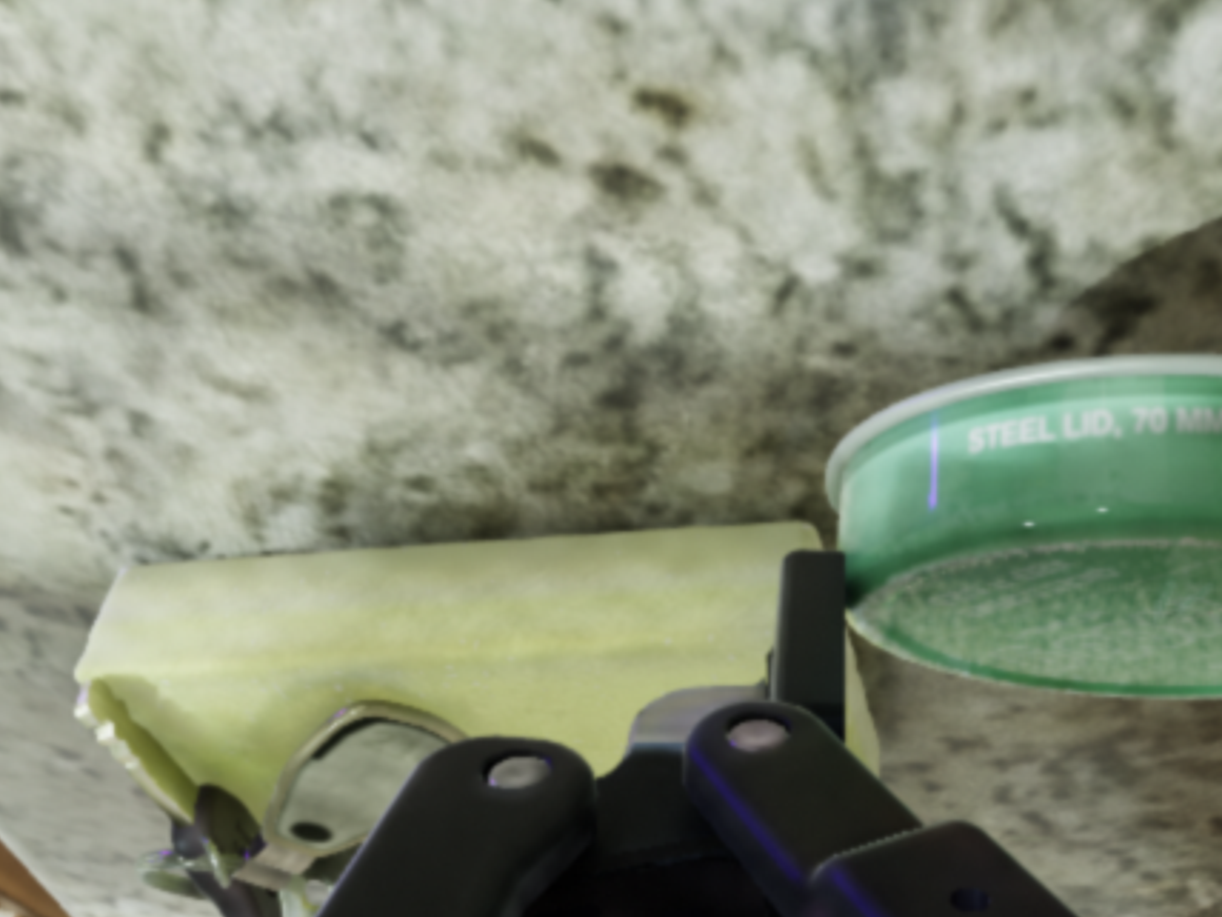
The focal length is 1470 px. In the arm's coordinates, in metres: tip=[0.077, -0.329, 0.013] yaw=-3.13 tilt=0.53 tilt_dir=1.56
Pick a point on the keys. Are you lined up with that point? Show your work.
Keys: at (261, 904)
Going straight down, the gripper lands at: (1118, 384)
Error right in the image ≈ -0.129 m
Error up in the image ≈ -0.095 m
Image right, in the arm's axes = (cos(yaw), sin(yaw)) = (cos(-3.13), sin(-3.13)) = (-1.000, -0.012)
Image up, in the arm's axes = (-sin(yaw), cos(yaw)) = (0.012, -1.000)
Move = error right × image right + error up × image up = -0.129 × (-1.000, -0.012) + (-0.095) × (0.012, -1.000) = (0.128, 0.097) m
Goal = tip + move = (0.077, -0.329) + (0.128, 0.097) = (0.205, -0.232) m
Distance to move = √(0.128² + 0.097²) = 0.161 m
Lined up (within 0.02 m)? 0.161 ≥ 0.02, so no
